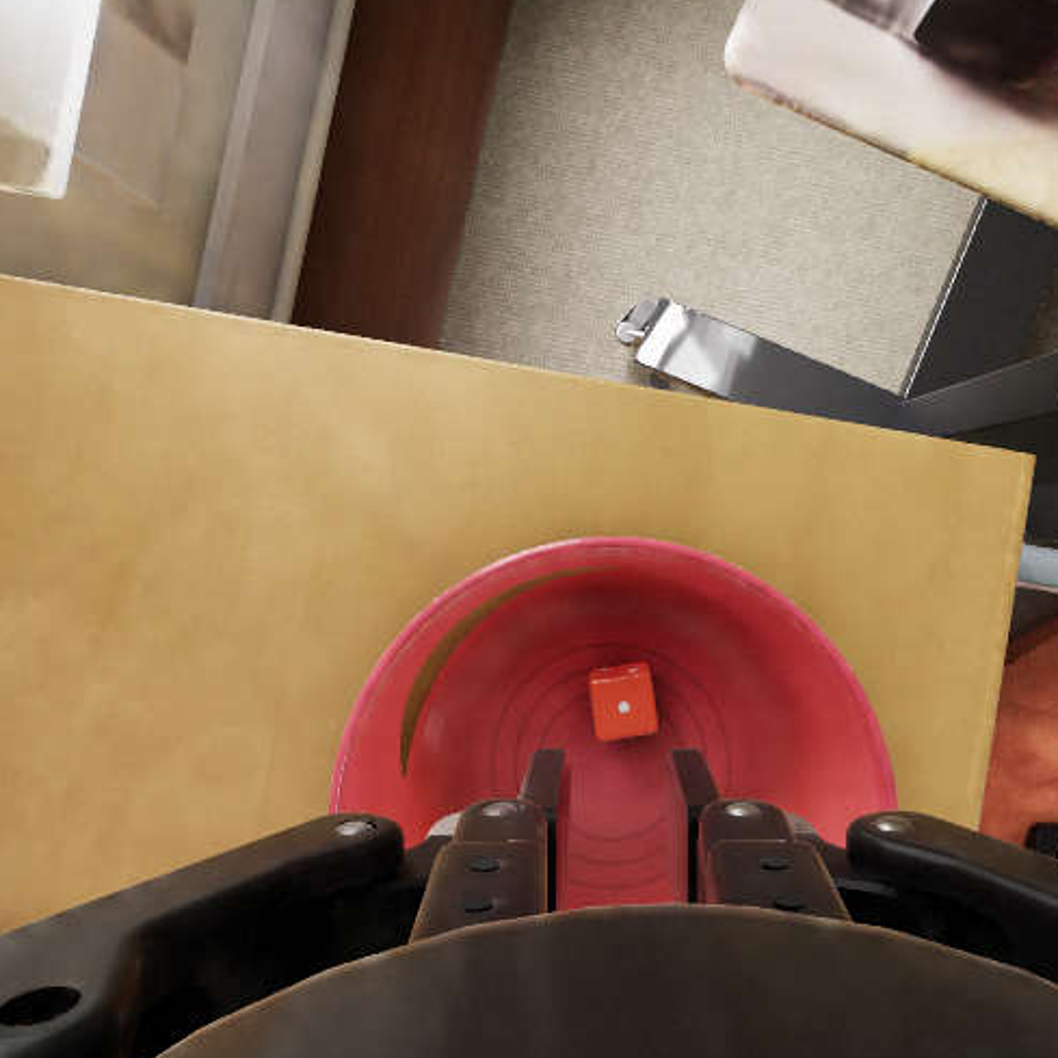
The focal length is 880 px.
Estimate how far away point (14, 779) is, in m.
0.233
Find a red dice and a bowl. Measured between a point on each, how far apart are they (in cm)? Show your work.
Red dice: at (617, 712), depth ~ 21.3 cm
Bowl: at (440, 654), depth ~ 21.6 cm
Gap across the image ~ 4.6 cm
Depth gap = 21.6 - 21.3 = 0.3 cm
Distance = sqrt(gap across the image**2 + depth gap**2) = sqrt(4.6**2 + 0.3**2) = 4.6 cm
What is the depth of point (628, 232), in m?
0.987
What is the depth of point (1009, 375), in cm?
65.6
